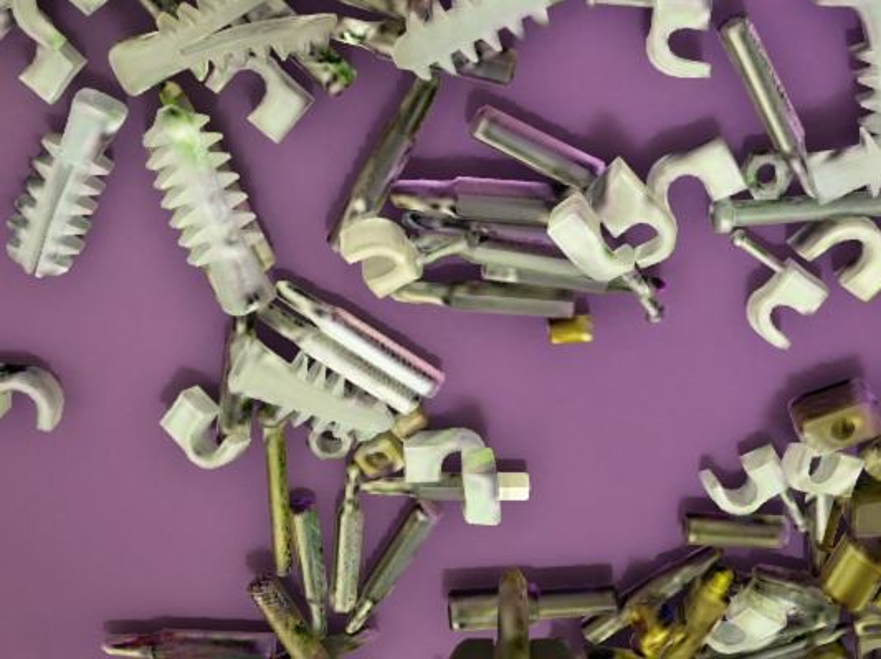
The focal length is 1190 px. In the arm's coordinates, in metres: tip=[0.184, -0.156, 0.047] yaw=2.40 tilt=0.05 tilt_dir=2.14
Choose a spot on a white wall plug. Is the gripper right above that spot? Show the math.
White wall plug: at (478, 12)
Spot straight below the gripper: (482, 314)
Error right in the picture: about 0.000 m
Error up in the picture: about 0.049 m
Picture right, in the arm's axes = (cos(yaw), sin(yaw)) = (cos(2.40), sin(2.40)) = (-0.737, 0.675)
Picture up, in the arm's axes = (-sin(yaw), cos(yaw)) = (-0.675, -0.737)
Move = error right * picture right + error up * picture up = 0.000 * (-0.737, 0.675) + 0.049 * (-0.675, -0.737) = (-0.033, -0.036) m
Target = tip + move = (0.184, -0.156) + (-0.033, -0.036) = (0.151, -0.192) m
Distance to move = sqrt((-0.033)^2 + (-0.036)^2) = 0.049 m
Lined up (within 0.02 m)? 0.049 >= 0.02, so no
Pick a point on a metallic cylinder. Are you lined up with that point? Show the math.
Metallic cylinder: at (706, 522)
Spot straight below the gripper: (482, 314)
Error right in the picture: about 0.037 m
Error up in the picture: about -0.038 m
Picture right, in the arm's axes = (cos(yaw), sin(yaw)) = (cos(2.40), sin(2.40)) = (-0.737, 0.675)
Picture up, in the arm's axes = (-sin(yaw), cos(yaw)) = (-0.675, -0.737)
Move = error right * picture right + error up * picture up = 0.037 * (-0.737, 0.675) + (-0.038) * (-0.675, -0.737) = (-0.002, 0.053) m
Target = tip + move = (0.184, -0.156) + (-0.002, 0.053) = (0.182, -0.103) m
Distance to move = sqrt((-0.002)^2 + 0.053^2) = 0.053 m
Lined up (within 0.02 m)? 0.053 >= 0.02, so no
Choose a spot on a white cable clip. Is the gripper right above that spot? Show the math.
White cable clip: at (481, 474)
Spot straight below the gripper: (482, 314)
Error right in the picture: about -0.001 m
Error up in the picture: about -0.021 m
Picture right, in the arm's axes = (cos(yaw), sin(yaw)) = (cos(2.40), sin(2.40)) = (-0.737, 0.675)
Picture up, in the arm's axes = (-sin(yaw), cos(yaw)) = (-0.675, -0.737)
Move = error right * picture right + error up * picture up = -0.001 * (-0.737, 0.675) + (-0.021) * (-0.675, -0.737) = (0.015, 0.015) m
Target = tip + move = (0.184, -0.156) + (0.015, 0.015) = (0.199, -0.141) m
Distance to move = sqrt(0.015^2 + 0.015^2) = 0.021 m
Lined up (within 0.02 m)? 0.021 >= 0.02, so no
